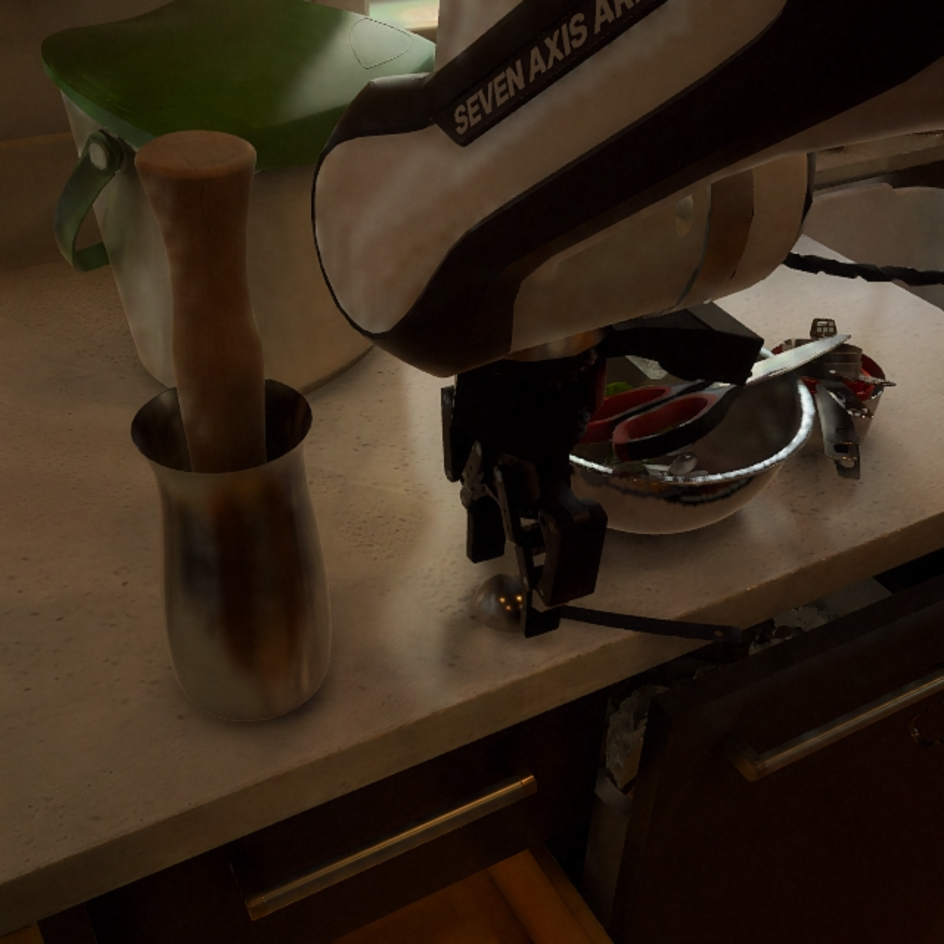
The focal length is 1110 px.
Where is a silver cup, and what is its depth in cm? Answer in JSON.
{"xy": [267, 660], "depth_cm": 53.9}
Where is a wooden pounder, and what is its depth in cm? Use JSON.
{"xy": [217, 400], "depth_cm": 47.7}
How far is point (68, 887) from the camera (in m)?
0.512
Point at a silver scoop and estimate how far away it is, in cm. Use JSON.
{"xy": [692, 629], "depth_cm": 62.7}
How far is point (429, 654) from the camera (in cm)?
61.0
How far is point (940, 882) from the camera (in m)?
1.039
